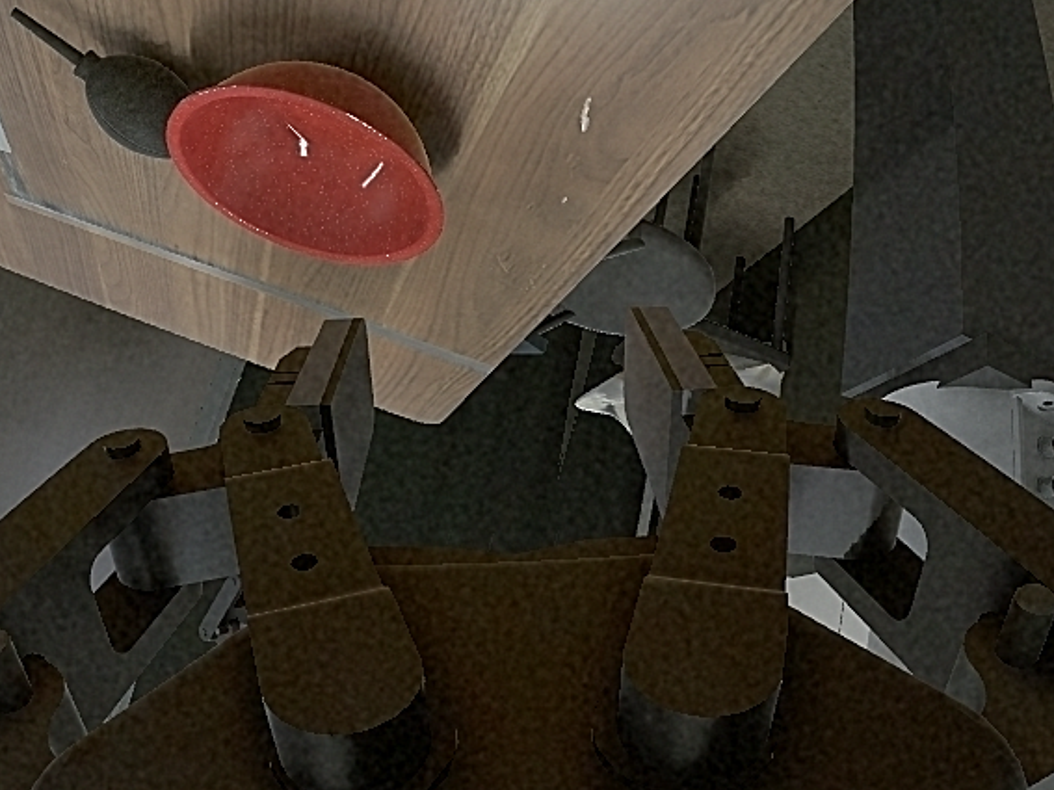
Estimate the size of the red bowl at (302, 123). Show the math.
Real size ≈ 15.0 cm
Edges: (178, 104), (444, 210)
Apparent size = √((444 - 178)² + (210 - 104)²) = 286 px
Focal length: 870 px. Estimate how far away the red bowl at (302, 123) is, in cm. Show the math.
Depth = focal length · real size / apparent size = 870 · 15.0 / 286 = 45.6 cm
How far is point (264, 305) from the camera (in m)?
0.783
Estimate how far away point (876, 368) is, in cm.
61.1
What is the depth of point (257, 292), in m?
0.760
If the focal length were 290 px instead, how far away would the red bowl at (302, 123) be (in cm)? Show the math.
Depth = focal length · real size / apparent size = 290 · 15.0 / 286 = 15.2 cm
